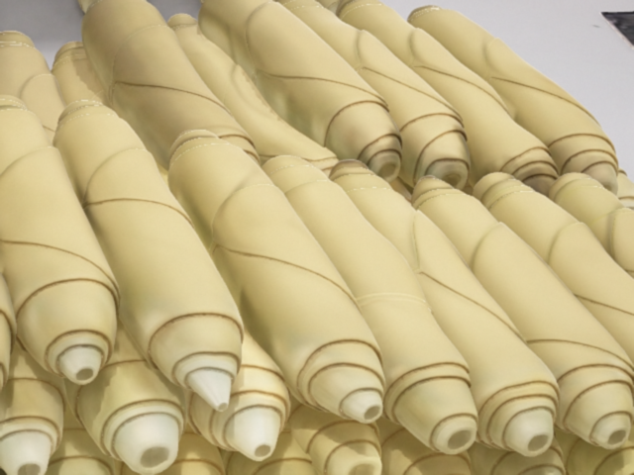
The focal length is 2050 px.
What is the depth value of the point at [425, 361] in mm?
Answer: I'd estimate 684 millimeters.
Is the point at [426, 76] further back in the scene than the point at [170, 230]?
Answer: Yep.
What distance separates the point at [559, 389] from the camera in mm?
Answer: About 701 millimeters.
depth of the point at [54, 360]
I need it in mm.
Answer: Depth: 642 millimeters.
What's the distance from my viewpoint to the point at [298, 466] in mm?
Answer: I'd say 682 millimeters.
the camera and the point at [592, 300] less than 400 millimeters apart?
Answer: Nope.
